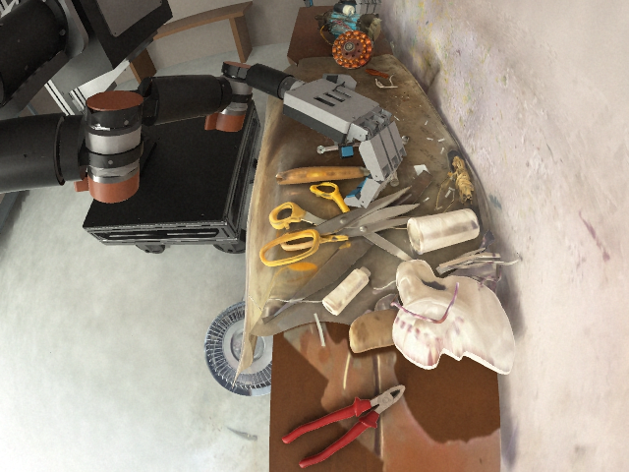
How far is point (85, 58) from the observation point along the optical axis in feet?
1.024

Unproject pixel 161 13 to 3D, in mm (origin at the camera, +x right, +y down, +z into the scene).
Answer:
(-380, -554, 444)

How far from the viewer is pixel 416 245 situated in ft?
1.411

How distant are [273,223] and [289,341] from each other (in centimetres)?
19.8

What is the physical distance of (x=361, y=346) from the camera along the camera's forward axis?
35.9cm

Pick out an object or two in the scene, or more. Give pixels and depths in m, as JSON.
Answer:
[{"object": "red handled pliers", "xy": [359, 429], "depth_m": 0.300}, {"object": "large yellow handled scissors", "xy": [326, 226], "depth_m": 0.445}, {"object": "large white thread spool", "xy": [433, 238], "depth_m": 0.385}, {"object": "small off-white spool", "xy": [349, 286], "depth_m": 0.387}]

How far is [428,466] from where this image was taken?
0.275m

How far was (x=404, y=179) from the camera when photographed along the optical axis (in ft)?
1.666

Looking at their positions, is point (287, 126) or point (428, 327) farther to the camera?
point (287, 126)

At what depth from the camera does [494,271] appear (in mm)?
366

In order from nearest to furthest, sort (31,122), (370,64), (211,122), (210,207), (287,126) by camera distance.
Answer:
1. (31,122)
2. (211,122)
3. (287,126)
4. (210,207)
5. (370,64)

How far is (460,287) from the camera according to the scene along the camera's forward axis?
337 mm

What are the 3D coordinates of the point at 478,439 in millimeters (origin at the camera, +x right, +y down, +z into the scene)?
(249, 309, 282)

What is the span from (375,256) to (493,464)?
16.34 inches

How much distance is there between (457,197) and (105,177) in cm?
58.0

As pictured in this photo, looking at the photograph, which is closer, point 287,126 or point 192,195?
point 287,126

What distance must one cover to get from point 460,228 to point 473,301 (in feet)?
0.384

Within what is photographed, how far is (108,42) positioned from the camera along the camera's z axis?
316 millimetres
